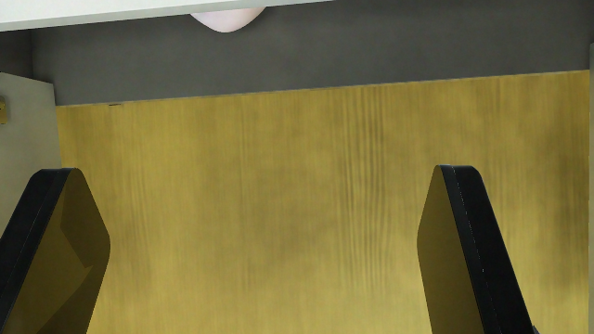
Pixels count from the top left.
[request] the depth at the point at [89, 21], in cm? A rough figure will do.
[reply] Depth: 29 cm.
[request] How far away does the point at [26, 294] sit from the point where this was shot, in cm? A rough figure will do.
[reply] I'd estimate 6 cm.
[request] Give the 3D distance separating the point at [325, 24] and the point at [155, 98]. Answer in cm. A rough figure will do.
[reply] Around 17 cm, point to point.
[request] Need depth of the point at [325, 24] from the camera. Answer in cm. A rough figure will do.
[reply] That's 45 cm.
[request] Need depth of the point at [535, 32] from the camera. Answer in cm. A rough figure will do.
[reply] About 43 cm from the camera.
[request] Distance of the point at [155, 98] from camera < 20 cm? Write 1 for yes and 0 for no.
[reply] 0
